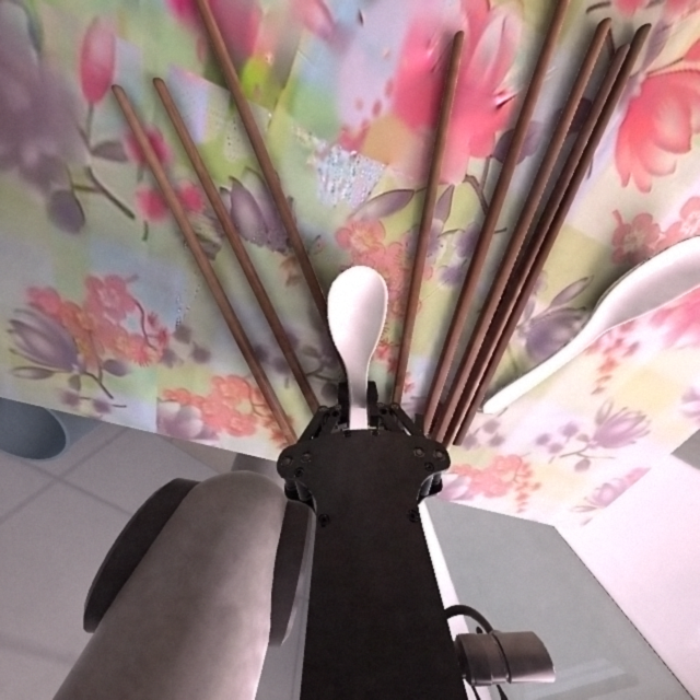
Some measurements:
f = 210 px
Between the point at (78, 261) and the point at (163, 137), the nearer to the camera turns out to be the point at (163, 137).
Between the point at (516, 498) and the brown chopstick at (515, 291), the one that comes first in depth is the brown chopstick at (515, 291).
The white spoon at (352, 312) sits 143 millimetres from the camera.
The image puts the point at (551, 171) at a depth of 125 millimetres.
The camera sees the point at (602, 233) at a depth of 138 millimetres.
Straight-line distance, the brown chopstick at (515, 291) to the white spoon at (352, 312): 111 millimetres.
The range from the camera to the point at (13, 56) is 104 millimetres.
